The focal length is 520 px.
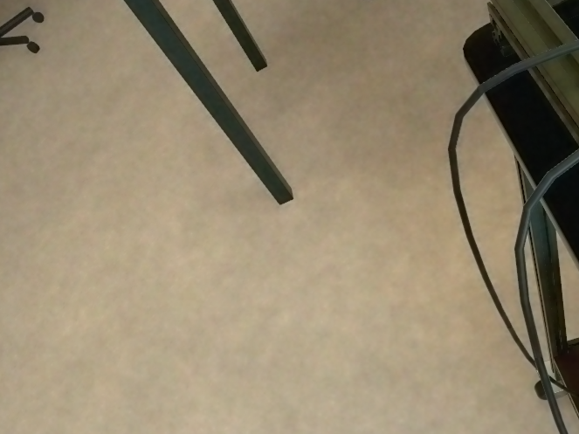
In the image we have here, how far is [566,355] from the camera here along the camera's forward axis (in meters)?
0.651

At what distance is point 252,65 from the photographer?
1716 mm

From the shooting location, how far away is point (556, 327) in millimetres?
613

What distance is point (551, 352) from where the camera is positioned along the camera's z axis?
2.149 feet

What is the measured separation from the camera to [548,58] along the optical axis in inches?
9.12

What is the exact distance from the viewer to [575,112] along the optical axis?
9.00 inches

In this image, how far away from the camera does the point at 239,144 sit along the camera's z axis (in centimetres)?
116.5

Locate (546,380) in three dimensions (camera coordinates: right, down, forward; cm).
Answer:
(12.4, 7.9, 24.1)

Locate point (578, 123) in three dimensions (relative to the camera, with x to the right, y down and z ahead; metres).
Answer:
(0.127, -0.040, 0.229)

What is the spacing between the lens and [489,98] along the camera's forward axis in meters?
0.311

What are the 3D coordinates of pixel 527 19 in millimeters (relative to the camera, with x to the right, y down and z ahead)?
(128, -105, 285)

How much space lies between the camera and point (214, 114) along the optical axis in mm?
1102

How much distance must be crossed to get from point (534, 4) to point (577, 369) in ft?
1.723

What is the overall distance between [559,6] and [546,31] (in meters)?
0.045

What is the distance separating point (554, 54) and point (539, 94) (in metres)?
0.069

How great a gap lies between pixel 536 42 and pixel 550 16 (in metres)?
0.019
